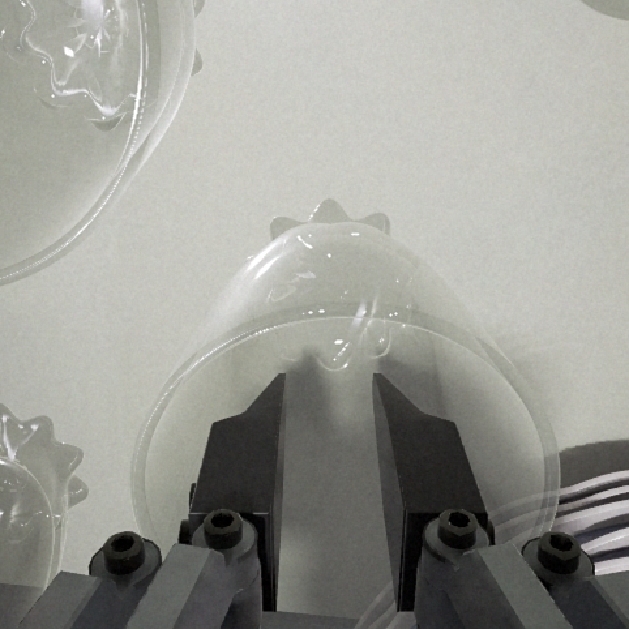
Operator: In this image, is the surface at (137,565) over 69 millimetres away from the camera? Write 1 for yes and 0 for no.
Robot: 1
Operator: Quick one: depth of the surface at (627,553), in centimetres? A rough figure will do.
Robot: About 18 centimetres from the camera.
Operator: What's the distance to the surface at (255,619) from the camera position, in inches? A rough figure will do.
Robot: It's about 4 inches away.
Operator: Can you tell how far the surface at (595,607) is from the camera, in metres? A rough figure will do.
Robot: The depth is 0.08 metres.
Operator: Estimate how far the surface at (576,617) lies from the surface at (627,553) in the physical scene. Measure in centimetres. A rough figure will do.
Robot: roughly 11 centimetres
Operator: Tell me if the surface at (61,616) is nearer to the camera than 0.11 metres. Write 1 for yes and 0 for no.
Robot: 1
